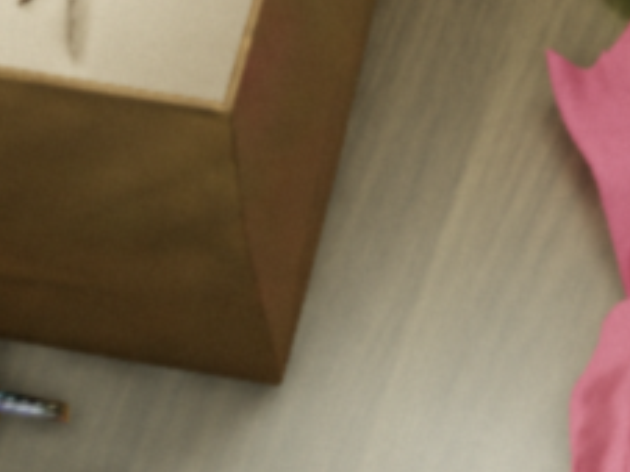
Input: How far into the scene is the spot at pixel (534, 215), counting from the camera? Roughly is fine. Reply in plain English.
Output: Maybe 2.5 meters.
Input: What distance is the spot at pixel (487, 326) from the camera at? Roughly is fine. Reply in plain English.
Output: It's about 2.4 meters away.
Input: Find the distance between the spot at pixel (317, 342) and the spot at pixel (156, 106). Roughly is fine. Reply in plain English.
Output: Estimated: 0.3 meters.
